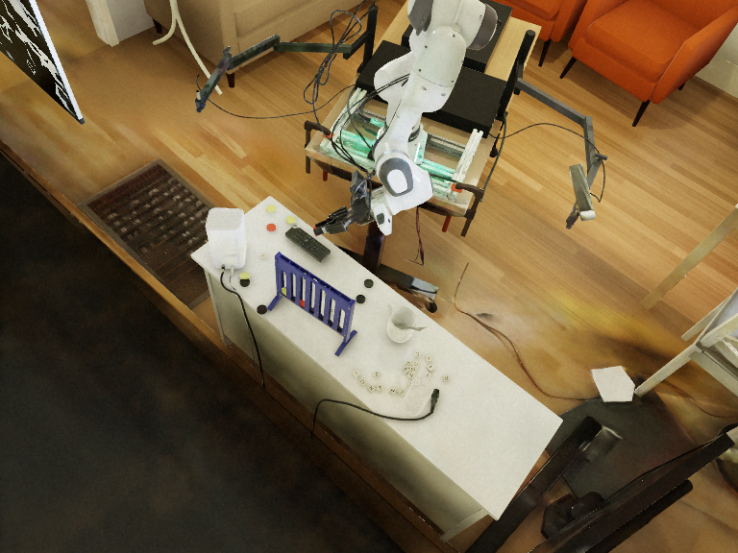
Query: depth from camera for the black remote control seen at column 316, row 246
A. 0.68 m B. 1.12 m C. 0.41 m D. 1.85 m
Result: D.
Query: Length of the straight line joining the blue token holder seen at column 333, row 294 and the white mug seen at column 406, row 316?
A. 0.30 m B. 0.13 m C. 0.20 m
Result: A.
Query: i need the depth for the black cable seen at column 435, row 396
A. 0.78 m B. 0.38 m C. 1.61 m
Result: C.
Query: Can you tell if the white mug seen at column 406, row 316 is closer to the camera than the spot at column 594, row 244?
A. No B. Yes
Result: B.
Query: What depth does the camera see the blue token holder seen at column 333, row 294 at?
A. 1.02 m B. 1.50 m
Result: B.
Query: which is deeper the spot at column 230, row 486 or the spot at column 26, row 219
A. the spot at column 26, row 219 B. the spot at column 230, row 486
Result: A.
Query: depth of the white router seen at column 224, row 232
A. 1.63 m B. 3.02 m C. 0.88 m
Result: A.
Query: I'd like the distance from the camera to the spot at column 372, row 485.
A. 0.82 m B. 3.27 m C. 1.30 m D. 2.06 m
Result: D.
